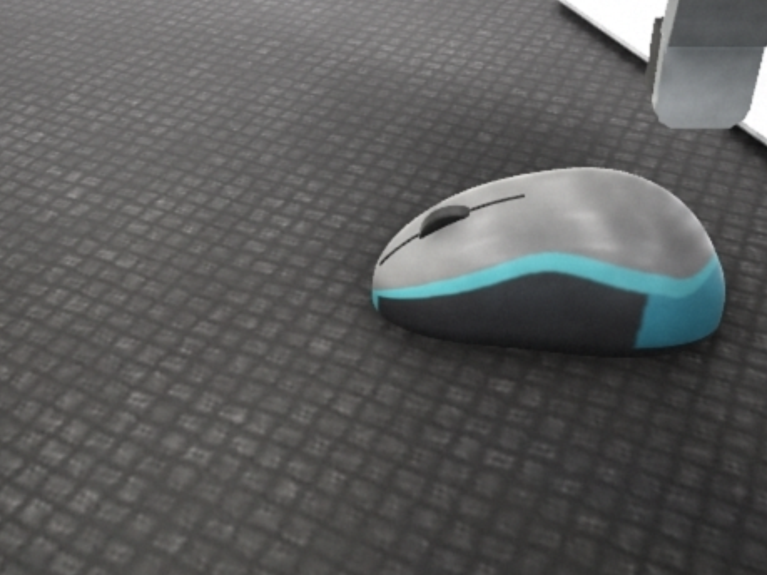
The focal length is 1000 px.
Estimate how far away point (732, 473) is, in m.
0.232
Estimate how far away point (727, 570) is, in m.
0.211
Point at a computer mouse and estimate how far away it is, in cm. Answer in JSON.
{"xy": [625, 278], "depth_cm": 25.3}
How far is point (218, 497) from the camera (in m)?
0.234
